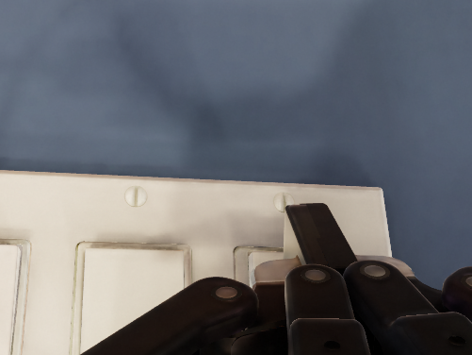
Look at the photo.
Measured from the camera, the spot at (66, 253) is 17.8 centimeters away.
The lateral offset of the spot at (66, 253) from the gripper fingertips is 6.6 centimeters to the left.
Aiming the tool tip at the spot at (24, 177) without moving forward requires 8.0 centimeters to the left and 1.0 centimeters up.
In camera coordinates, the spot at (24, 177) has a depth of 18.5 centimeters.
